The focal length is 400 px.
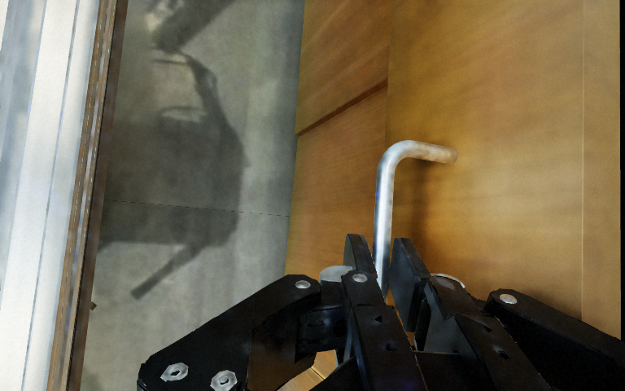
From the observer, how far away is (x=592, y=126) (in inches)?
5.04

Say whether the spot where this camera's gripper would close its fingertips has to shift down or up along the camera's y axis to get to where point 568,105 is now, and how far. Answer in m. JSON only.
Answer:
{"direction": "up", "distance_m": 0.057}

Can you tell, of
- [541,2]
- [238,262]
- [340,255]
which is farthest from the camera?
[238,262]

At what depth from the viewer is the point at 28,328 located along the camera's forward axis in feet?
0.241

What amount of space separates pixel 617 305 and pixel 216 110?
33.83 inches

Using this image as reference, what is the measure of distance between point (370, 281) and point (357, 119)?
1.624 ft

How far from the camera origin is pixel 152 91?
2.775 feet

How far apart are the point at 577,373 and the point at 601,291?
3.5cm

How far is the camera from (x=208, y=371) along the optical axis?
3.18 inches

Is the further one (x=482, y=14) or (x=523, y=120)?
(x=482, y=14)

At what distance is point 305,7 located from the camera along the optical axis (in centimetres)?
86.3

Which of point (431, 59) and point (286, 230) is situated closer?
point (431, 59)

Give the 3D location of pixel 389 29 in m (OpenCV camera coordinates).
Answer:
(0.100, -0.216, 0.520)

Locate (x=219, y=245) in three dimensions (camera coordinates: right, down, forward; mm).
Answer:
(-206, 110, 878)

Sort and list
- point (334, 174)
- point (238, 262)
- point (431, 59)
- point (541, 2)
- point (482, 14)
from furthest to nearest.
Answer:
point (238, 262) > point (334, 174) > point (431, 59) > point (482, 14) > point (541, 2)

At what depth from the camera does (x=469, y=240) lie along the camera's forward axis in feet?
0.544

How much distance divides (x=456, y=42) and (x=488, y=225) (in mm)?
88

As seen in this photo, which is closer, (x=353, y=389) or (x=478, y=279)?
(x=353, y=389)

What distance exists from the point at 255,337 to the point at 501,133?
0.122 metres

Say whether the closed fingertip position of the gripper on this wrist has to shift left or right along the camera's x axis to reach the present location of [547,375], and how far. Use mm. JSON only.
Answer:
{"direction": "right", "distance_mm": 37}

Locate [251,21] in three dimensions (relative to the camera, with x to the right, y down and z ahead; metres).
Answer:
(-0.145, -0.410, 0.938)

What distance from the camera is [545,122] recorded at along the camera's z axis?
0.139m

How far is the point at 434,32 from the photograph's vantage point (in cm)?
20.3

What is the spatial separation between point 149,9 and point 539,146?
917 mm

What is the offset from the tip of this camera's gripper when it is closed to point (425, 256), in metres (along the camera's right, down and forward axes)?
(0.027, 0.002, 0.019)

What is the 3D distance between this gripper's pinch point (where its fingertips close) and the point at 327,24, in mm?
653

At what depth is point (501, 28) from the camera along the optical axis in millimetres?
162
